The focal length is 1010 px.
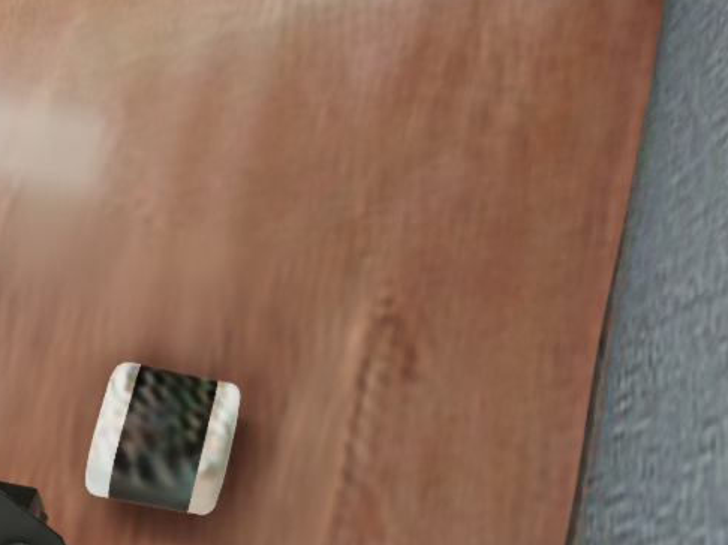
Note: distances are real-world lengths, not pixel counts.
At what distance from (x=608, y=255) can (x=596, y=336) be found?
0.090 feet

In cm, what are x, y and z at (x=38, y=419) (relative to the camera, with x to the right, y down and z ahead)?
(-9.1, 4.1, 28.1)

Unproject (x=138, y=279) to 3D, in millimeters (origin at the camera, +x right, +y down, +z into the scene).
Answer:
(-66, 2, 296)

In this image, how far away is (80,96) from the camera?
12.09 inches

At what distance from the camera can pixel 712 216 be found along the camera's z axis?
0.273 m

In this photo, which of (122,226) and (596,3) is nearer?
(122,226)

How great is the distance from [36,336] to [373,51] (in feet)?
0.457

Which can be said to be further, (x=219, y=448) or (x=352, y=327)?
(x=352, y=327)

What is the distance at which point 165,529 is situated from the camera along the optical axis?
280 millimetres

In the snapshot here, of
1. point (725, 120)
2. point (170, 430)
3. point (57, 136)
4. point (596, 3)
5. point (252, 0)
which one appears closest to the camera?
point (170, 430)

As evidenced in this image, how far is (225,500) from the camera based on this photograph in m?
0.285

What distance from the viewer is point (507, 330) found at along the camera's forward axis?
0.314m

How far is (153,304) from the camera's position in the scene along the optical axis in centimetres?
29.5

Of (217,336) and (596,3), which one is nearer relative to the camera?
(217,336)

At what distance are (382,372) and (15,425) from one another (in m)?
0.106

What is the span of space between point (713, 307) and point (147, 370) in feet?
0.481

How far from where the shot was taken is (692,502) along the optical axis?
242 millimetres

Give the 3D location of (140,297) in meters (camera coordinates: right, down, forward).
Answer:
(-0.066, 0.007, 0.295)

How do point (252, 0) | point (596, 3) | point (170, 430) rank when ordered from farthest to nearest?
point (596, 3) → point (252, 0) → point (170, 430)

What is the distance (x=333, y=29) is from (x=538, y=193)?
0.086 meters

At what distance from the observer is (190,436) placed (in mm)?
254

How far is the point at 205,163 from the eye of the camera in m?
0.309

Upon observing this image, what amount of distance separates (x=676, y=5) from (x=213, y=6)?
15.5 centimetres
